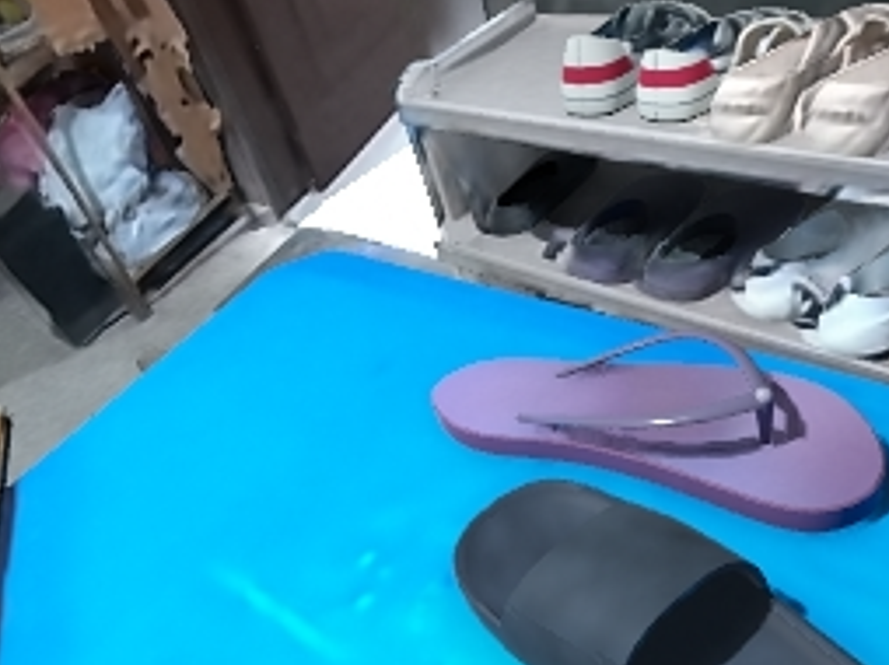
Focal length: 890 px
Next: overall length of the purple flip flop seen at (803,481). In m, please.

0.236 m.

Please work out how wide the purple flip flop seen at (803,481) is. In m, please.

0.090 m.

